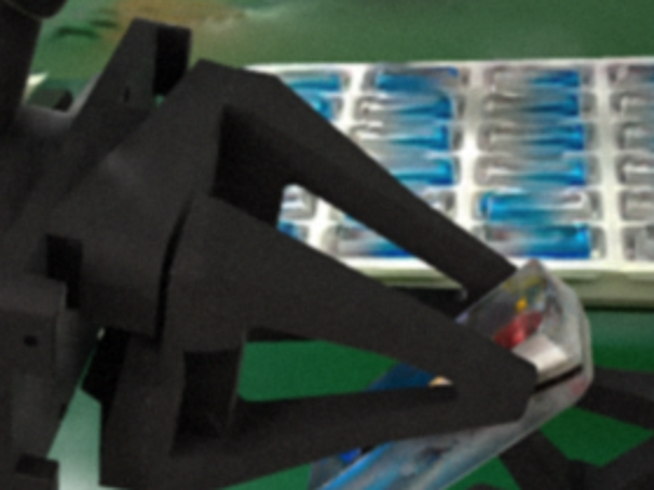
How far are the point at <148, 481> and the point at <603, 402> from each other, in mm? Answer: 113 millimeters
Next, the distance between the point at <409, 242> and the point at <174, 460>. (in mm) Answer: 68 millimeters
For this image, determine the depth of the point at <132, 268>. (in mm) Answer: 206 millimeters
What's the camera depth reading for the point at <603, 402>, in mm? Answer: 284 millimeters
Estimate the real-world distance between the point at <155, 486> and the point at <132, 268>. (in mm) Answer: 57 millimeters
